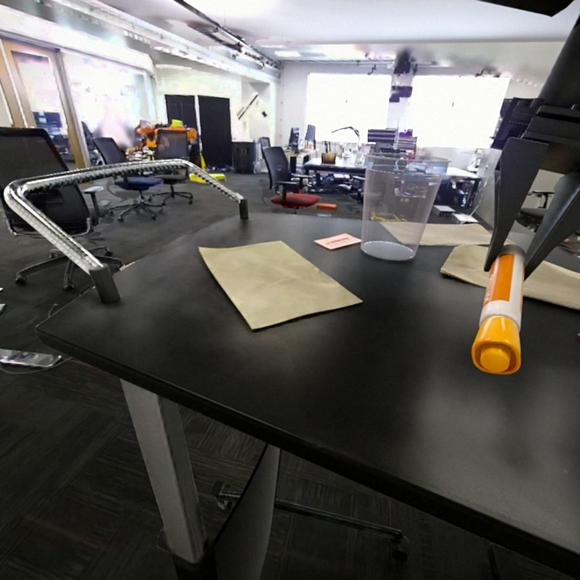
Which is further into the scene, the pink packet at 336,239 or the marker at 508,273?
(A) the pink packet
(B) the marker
(A)
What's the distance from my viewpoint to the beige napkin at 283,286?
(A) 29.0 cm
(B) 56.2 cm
(A)
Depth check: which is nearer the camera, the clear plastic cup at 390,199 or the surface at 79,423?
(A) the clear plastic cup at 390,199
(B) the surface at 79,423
(A)
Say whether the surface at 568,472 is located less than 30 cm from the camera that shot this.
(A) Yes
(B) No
(A)
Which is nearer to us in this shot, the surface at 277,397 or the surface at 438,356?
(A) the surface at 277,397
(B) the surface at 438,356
(A)
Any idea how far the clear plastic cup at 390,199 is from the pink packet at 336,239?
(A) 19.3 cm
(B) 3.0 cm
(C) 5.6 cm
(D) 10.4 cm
(D)
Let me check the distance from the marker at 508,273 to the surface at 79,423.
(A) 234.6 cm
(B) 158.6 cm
(B)
